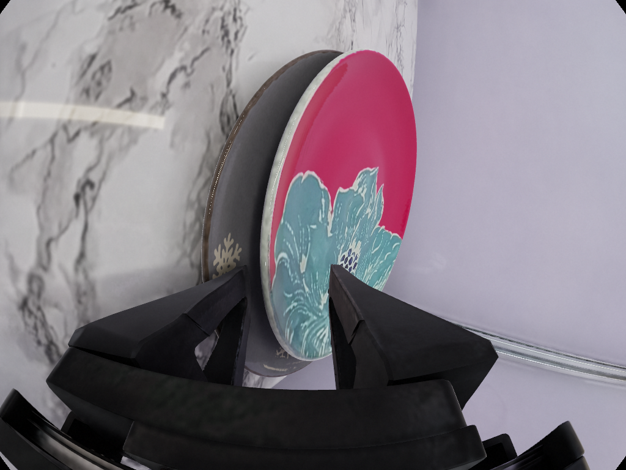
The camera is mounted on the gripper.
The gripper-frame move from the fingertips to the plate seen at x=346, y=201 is 0.031 m to the right, 0.010 m up and 0.075 m forward.
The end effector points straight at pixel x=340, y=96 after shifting 0.023 m to the right and 0.077 m up.
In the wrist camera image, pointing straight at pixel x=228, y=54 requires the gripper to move up.
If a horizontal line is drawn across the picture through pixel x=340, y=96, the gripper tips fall below it.
